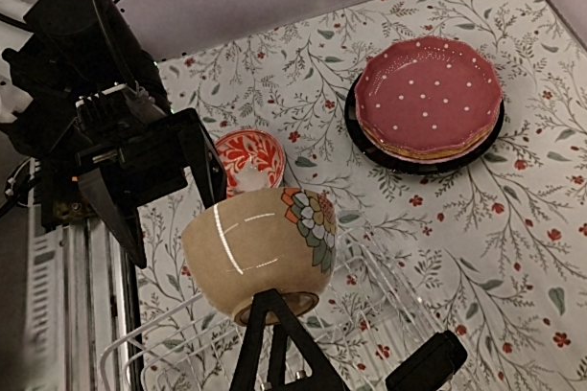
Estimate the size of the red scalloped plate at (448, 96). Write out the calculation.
Real size ~ 19.4 cm
Opposite edges: (356, 107), (498, 82)
Apparent size = sqrt((498 - 356)**2 + (107 - 82)**2) = 144 px
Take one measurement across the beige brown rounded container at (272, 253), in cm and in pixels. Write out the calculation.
Real size ~ 10.6 cm
Opposite edges: (188, 268), (338, 243)
Apparent size = sqrt((338 - 188)**2 + (268 - 243)**2) = 152 px
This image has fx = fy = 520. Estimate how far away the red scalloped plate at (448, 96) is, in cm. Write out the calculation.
Depth = focal length * real size / apparent size = 520 * 19.4 / 144 = 70.1 cm
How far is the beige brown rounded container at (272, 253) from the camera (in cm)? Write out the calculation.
Depth = focal length * real size / apparent size = 520 * 10.6 / 152 = 36.3 cm
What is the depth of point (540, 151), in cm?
71.1
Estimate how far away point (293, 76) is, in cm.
83.4
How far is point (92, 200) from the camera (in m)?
0.399
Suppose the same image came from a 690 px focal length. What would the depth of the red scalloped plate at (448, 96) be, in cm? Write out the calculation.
Depth = focal length * real size / apparent size = 690 * 19.4 / 144 = 93.0 cm
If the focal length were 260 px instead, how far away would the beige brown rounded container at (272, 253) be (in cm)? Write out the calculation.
Depth = focal length * real size / apparent size = 260 * 10.6 / 152 = 18.1 cm
